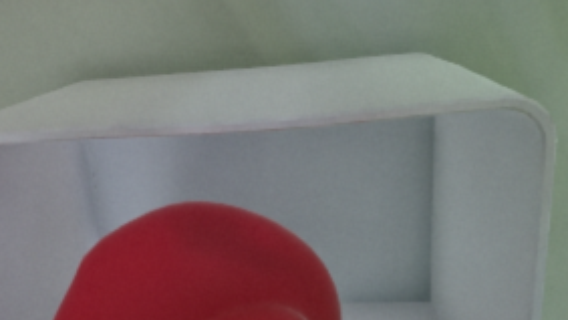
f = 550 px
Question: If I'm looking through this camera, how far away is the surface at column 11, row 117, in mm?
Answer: 102 mm

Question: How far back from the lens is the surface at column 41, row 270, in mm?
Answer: 135 mm

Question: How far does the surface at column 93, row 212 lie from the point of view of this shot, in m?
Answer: 0.169 m

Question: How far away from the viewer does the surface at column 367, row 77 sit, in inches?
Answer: 4.6 in

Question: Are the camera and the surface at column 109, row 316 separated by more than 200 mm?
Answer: No

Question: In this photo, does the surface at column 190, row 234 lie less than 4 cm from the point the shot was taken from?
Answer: No

